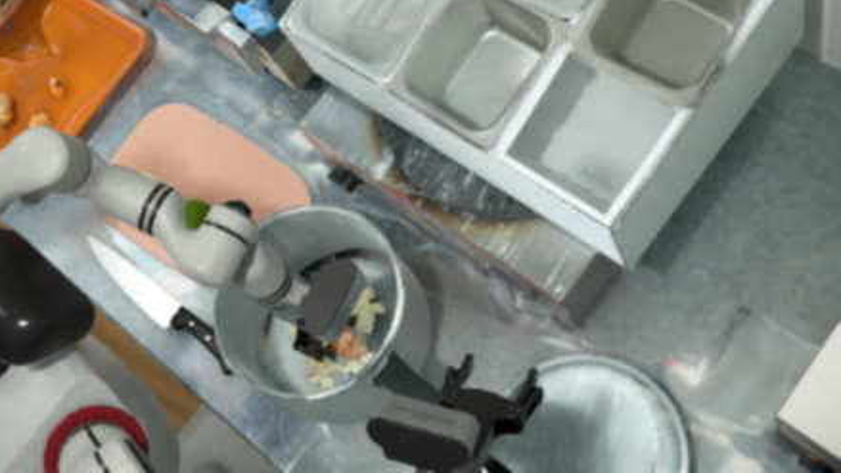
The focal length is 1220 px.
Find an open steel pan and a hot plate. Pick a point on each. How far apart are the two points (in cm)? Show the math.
Open steel pan: at (631, 16), depth ≈ 144.5 cm
Hot plate: at (397, 165), depth ≈ 157.1 cm
Gap in the image plane ≈ 32.6 cm
Depth gap = 157.1 - 144.5 = 12.6 cm
Total distance = sqrt(gap in the image plane^2 + depth gap^2) = sqrt(32.6^2 + 12.6^2) = 35.0 cm
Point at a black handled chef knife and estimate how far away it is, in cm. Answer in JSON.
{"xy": [169, 311], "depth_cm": 172.1}
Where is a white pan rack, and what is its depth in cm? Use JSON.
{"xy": [590, 156], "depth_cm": 148.3}
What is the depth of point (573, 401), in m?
1.510
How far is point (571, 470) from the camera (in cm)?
147.9
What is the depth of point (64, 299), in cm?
124.7
